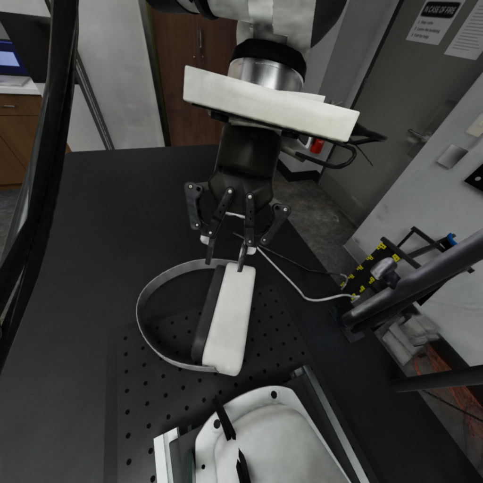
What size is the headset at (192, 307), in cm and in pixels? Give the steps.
Real size ≈ 18.9 cm
Opposite edges: (184, 368), (200, 259)
Size in pixels = √((200 - 184)² + (368 - 259)²) = 110 px
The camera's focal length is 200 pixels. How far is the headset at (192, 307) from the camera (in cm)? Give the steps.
Depth = focal length × real size / size in pixels = 200 × 18.9 / 110 = 34.4 cm
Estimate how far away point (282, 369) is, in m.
0.330
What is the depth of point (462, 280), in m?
1.212
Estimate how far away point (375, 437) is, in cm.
29.8
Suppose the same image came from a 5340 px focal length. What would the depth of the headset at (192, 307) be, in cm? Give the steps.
Depth = focal length × real size / size in pixels = 5340 × 18.9 / 110 = 917.5 cm
